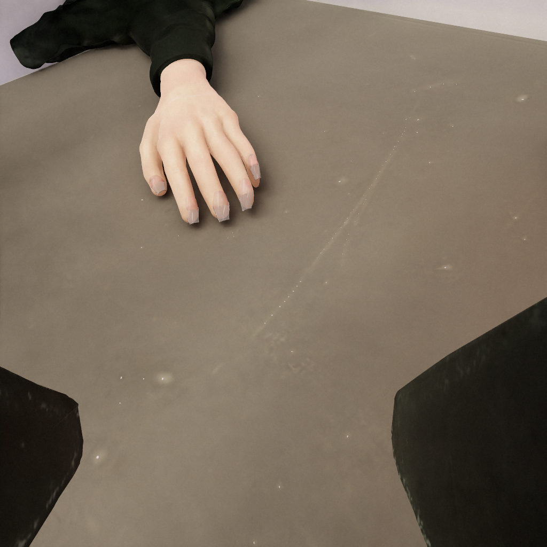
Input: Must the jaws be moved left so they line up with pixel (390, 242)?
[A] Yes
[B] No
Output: B
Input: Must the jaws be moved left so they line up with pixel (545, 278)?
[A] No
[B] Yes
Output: A
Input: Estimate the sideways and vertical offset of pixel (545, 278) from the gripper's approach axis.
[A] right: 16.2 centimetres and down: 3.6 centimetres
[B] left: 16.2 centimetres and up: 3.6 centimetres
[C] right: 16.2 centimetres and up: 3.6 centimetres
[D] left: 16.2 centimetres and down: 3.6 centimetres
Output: A
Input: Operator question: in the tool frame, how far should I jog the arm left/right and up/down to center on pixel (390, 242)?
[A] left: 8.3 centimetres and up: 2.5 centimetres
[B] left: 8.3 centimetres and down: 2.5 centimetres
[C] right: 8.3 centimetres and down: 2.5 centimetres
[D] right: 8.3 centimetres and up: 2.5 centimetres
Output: C
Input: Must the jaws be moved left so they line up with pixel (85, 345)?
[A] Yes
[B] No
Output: A
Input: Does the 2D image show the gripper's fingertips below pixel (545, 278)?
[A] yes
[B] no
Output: A
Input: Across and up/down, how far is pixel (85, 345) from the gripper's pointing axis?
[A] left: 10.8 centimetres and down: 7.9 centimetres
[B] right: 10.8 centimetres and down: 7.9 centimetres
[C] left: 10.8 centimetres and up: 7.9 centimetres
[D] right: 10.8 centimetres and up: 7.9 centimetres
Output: A
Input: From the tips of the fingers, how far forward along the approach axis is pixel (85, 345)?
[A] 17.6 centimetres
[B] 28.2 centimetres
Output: A
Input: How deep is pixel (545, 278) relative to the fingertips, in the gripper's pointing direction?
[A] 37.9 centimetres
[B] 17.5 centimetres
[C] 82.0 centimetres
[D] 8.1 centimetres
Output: B
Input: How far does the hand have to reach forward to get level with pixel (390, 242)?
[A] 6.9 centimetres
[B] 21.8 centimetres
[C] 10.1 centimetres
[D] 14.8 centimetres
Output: B
